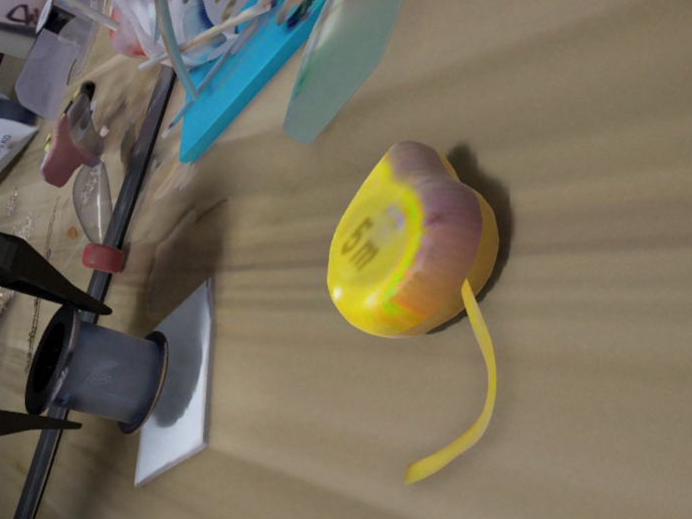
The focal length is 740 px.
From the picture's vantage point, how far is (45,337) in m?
0.477

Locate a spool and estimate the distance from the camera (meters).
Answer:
[74, 348], 0.432 meters

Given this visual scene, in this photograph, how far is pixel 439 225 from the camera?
0.943ft

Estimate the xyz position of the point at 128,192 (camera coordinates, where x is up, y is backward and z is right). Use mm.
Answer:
(64, -718, -206)

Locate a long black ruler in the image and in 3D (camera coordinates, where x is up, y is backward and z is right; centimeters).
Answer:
(152, 112), at (14.4, -74.1, -18.9)

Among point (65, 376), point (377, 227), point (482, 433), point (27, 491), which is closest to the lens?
point (482, 433)

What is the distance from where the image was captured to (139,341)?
475mm

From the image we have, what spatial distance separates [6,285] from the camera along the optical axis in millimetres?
462

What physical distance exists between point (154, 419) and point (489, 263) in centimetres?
30.3

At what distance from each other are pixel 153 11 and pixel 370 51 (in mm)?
234

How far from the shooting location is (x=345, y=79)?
0.419 metres

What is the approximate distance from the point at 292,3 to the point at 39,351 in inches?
11.12

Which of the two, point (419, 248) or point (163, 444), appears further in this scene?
point (163, 444)

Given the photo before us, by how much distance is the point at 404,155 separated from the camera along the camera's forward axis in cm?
31.8

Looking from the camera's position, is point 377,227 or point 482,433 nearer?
point 482,433

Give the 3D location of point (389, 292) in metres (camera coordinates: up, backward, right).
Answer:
(-0.013, -0.294, 0.017)

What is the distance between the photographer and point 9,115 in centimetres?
118.9

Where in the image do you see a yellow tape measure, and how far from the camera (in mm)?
(449, 238), 286 mm

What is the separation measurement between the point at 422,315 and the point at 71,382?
9.55 inches

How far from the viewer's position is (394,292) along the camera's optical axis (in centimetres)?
29.2
